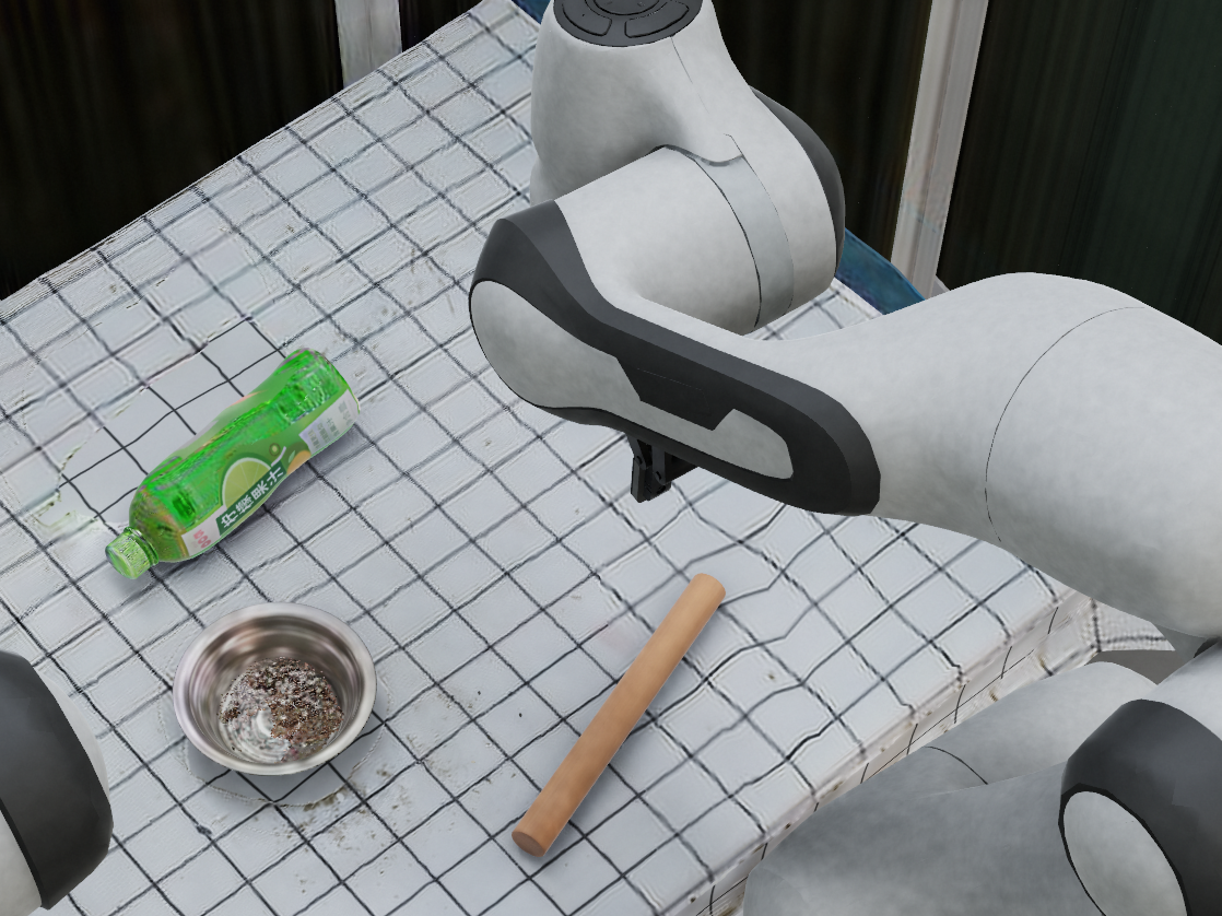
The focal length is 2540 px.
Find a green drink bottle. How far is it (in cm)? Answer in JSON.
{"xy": [242, 473], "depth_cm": 176.2}
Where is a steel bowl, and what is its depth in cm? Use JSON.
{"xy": [202, 666], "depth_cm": 169.9}
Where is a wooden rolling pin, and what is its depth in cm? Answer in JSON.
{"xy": [613, 729], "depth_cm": 168.5}
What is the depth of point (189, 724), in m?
1.665
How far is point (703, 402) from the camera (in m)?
1.060
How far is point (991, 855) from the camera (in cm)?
114.8
